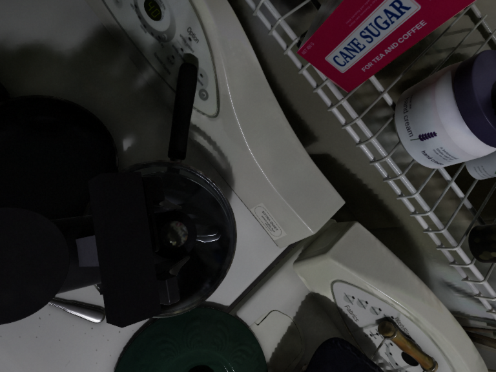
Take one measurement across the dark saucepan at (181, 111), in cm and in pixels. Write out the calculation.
True size ≈ 2.6 cm
Edges: (173, 111), (191, 113)
Size in pixels = √((191 − 173)² + (113 − 111)²) = 18 px
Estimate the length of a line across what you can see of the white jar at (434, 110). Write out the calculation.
True size ≈ 9.0 cm
Edges: (422, 80), (455, 164)
Size in pixels = √((455 − 422)² + (164 − 80)²) = 90 px
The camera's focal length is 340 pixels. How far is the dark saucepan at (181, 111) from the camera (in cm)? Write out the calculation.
Depth = focal length × true size / size in pixels = 340 × 2.6 / 18 = 49.1 cm
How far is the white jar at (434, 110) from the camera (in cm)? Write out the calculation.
Depth = focal length × true size / size in pixels = 340 × 9.0 / 90 = 34.0 cm
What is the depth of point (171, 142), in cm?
46.9
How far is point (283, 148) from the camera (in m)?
0.580
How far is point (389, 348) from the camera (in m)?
0.589
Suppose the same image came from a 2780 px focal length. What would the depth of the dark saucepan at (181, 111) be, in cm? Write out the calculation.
Depth = focal length × true size / size in pixels = 2780 × 2.6 / 18 = 401.6 cm
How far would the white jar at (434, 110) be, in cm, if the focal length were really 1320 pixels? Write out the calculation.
Depth = focal length × true size / size in pixels = 1320 × 9.0 / 90 = 132.0 cm
